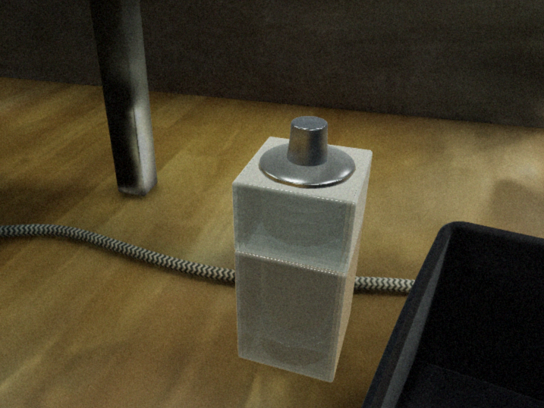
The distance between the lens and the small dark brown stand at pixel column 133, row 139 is 259 mm.
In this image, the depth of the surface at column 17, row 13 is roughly 442 mm.
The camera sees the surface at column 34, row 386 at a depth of 165 mm.
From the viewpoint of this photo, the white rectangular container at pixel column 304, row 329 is 158 mm away.
